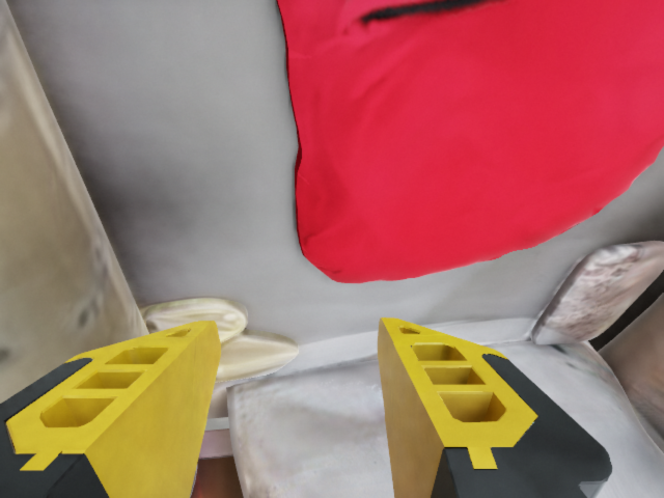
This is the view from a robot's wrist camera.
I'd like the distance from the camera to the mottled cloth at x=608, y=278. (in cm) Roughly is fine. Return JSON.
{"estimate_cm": 36}
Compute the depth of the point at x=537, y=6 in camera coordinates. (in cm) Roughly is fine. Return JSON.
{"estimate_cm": 17}
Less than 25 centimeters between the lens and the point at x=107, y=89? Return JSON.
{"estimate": true}
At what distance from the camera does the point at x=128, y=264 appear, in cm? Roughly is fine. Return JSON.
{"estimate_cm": 28}
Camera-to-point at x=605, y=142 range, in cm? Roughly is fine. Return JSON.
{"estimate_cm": 23}
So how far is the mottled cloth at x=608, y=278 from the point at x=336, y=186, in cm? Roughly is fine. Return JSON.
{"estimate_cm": 29}
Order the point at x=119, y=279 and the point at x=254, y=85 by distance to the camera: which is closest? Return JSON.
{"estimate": "point at x=254, y=85"}
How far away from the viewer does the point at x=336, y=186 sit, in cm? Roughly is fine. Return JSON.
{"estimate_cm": 23}
